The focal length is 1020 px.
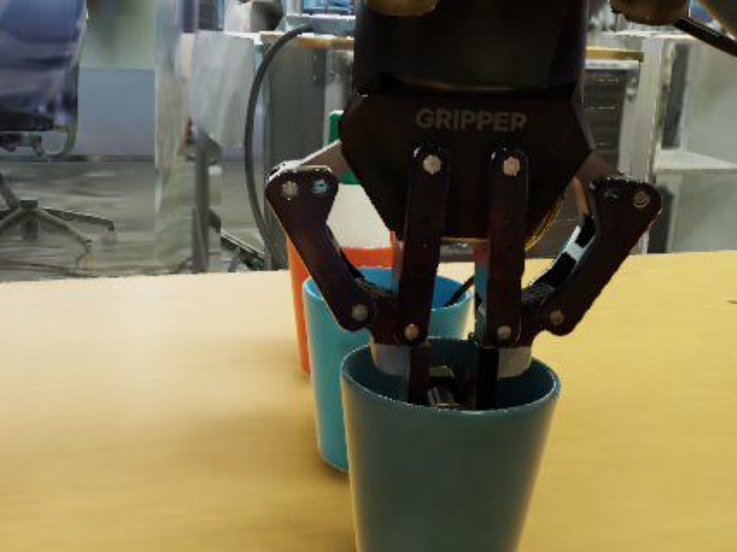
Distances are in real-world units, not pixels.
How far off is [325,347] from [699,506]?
0.597 ft

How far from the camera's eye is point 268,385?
1.884 feet

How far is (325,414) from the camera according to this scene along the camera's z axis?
46.4 centimetres

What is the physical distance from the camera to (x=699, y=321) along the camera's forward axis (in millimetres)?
745

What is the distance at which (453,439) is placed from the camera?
12.96 inches

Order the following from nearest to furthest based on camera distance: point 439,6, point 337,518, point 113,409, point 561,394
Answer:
point 439,6, point 337,518, point 113,409, point 561,394

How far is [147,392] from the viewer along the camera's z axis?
0.55 metres

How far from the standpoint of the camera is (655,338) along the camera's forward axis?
69.9 centimetres

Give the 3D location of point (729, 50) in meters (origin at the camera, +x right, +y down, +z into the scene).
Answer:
(0.112, -0.070, 0.318)

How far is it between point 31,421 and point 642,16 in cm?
37.3

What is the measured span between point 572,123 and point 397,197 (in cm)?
6.1

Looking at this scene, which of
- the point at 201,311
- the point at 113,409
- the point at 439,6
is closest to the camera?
the point at 439,6

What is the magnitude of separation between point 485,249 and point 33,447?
0.835 ft

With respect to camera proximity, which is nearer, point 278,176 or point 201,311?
point 278,176

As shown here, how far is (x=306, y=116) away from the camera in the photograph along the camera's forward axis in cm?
208.9

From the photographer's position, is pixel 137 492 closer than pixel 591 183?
No

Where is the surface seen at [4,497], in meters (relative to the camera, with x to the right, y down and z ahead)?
(-0.155, 0.094, 0.430)

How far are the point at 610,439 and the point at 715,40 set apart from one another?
26.3 cm

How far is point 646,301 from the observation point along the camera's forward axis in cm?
79.3

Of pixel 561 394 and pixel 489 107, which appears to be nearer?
pixel 489 107

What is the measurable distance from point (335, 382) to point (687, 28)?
215 millimetres

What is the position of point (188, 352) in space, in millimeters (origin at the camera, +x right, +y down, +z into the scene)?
(-110, 47, 621)

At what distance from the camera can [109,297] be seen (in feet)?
2.38
